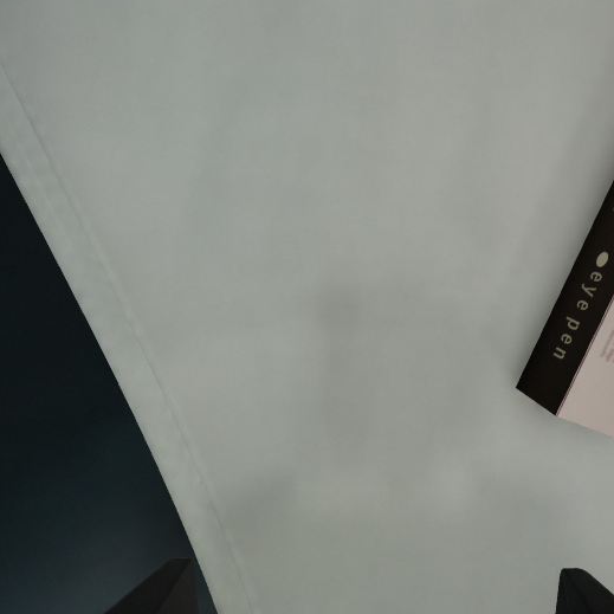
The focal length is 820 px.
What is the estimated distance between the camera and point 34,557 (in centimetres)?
100.6

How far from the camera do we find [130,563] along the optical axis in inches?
41.07

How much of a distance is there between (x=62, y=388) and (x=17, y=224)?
19.7 centimetres

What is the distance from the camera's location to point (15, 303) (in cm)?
92.1

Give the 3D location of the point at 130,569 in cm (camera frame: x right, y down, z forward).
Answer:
(-22.2, 33.1, 104.5)

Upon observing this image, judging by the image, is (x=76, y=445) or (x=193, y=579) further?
(x=76, y=445)

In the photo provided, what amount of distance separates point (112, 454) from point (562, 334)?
859 mm

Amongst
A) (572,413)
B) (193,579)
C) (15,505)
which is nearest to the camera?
(193,579)

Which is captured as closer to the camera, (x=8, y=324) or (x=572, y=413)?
(x=572, y=413)

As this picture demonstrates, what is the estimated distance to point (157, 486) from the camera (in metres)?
1.026

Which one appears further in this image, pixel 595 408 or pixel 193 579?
pixel 595 408

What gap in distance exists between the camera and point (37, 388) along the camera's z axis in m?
0.952

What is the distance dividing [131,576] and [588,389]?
948 millimetres

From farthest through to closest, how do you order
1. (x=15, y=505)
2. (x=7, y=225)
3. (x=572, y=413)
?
(x=15, y=505) > (x=7, y=225) > (x=572, y=413)

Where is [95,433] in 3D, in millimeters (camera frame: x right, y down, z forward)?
(-252, 151, 986)

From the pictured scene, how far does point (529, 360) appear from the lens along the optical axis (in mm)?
221

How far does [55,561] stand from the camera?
3.329 feet

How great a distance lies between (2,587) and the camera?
1.005 meters

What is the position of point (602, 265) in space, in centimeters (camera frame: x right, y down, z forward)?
(7.5, -1.1, 20.7)

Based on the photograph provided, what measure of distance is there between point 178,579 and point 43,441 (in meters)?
0.925

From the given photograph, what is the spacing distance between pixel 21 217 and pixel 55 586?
459 millimetres

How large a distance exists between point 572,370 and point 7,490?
0.899 m

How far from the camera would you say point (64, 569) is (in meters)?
1.021
